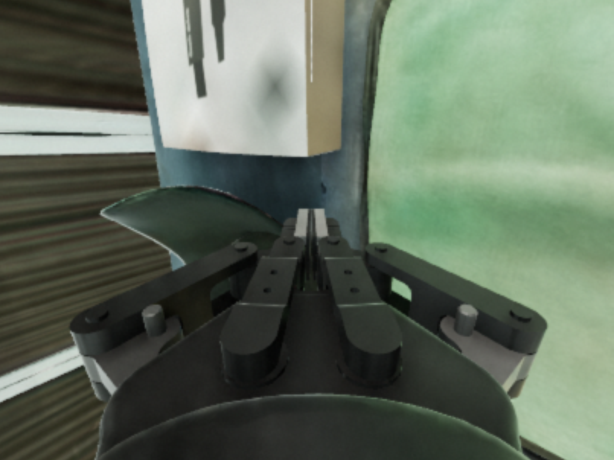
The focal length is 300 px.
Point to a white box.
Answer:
(233, 22)

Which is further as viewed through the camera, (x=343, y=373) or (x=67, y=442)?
(x=67, y=442)

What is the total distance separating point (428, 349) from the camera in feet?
0.23

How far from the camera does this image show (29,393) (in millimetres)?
612

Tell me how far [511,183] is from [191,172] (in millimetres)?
337

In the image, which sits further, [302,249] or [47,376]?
[47,376]

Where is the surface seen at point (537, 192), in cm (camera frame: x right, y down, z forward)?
(11.3, -1.9, 14.1)

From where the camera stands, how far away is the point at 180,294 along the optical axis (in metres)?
0.09

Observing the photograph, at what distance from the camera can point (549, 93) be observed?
0.13m

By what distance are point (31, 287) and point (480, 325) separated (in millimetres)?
688

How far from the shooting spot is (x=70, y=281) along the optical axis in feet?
1.86

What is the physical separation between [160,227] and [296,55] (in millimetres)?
184

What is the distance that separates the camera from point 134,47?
50.3 cm

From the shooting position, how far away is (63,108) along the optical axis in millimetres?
412

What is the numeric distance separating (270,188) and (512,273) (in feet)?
0.66

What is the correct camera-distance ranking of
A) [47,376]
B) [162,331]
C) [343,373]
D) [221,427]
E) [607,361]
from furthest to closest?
1. [47,376]
2. [607,361]
3. [162,331]
4. [343,373]
5. [221,427]

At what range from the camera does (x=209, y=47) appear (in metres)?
0.23

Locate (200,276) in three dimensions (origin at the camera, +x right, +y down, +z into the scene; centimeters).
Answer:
(-3.4, 1.5, 9.7)
